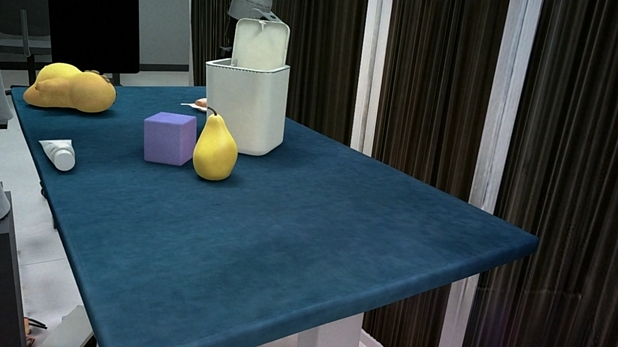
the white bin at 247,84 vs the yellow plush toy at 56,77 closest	The white bin.
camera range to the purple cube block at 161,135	87 cm.
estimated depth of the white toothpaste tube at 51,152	81 cm.
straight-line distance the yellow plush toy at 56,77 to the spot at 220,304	86 cm.
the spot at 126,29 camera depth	244 cm.
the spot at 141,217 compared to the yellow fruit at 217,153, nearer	The spot at 141,217.
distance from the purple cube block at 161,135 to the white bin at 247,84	18 cm.
